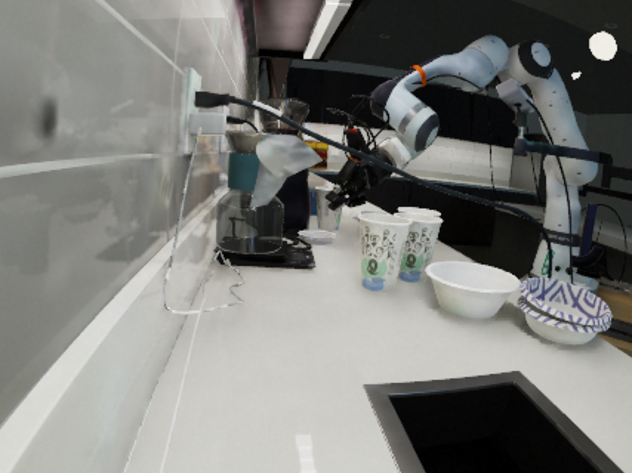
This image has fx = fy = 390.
lens-to-black scale at x=295, y=257 distance ... 742 millimeters
lens-to-point x=19, y=133 distance ... 130 millimeters
lens-to-white bowl at x=464, y=297 distance ... 502 millimeters
lens-to-patterned paper bowl at x=573, y=308 distance ... 501 millimeters
lens-to-black power plug at x=224, y=101 distance ... 496 millimeters
lens-to-paper cup at x=382, y=232 distance ... 584 millimeters
the wall socket at x=193, y=80 distance to camera ... 467 millimeters
